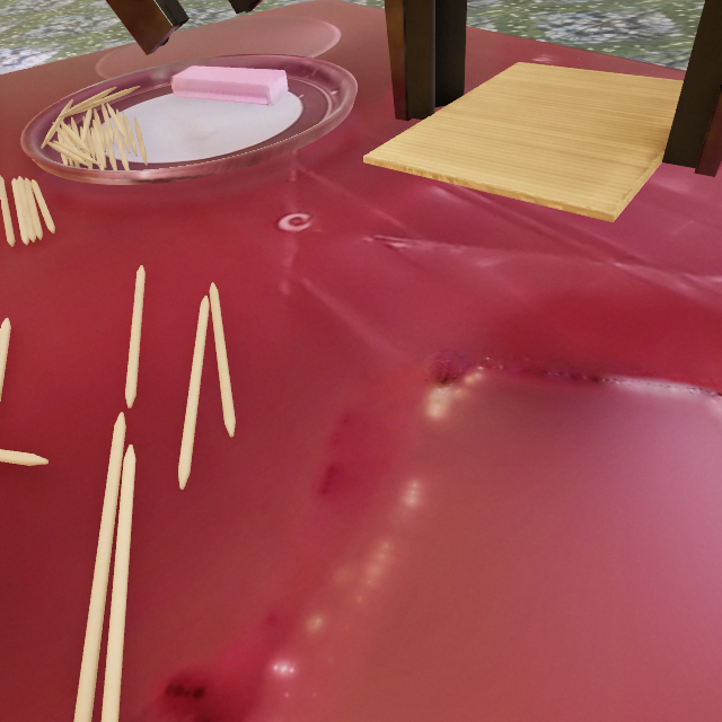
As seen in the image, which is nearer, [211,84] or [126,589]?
[126,589]

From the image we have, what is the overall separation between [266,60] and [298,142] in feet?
0.393

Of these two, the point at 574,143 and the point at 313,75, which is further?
the point at 313,75

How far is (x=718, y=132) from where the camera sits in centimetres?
12.9

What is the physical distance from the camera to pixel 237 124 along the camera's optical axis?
260mm

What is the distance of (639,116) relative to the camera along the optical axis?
0.520ft

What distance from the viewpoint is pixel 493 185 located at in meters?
0.136

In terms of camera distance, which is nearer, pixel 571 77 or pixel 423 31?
pixel 423 31

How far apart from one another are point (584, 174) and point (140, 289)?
4.77 inches

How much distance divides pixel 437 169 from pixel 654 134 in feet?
0.187

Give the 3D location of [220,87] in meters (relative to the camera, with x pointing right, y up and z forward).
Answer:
(-0.066, 0.129, 0.278)

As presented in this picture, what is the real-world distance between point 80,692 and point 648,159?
0.155 m

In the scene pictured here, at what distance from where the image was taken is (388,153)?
6.08 inches

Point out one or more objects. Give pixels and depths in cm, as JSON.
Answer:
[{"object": "loose tan stick", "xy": [199, 363], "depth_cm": 14.1}, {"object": "flat tan wooden panel", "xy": [555, 114], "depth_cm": 16.5}, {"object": "pink eraser", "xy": [207, 82], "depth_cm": 28.0}]

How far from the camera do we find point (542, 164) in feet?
0.467

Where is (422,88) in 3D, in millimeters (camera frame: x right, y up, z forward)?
(18, 78, 168)

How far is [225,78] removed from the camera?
278 millimetres

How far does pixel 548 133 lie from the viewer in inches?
6.11
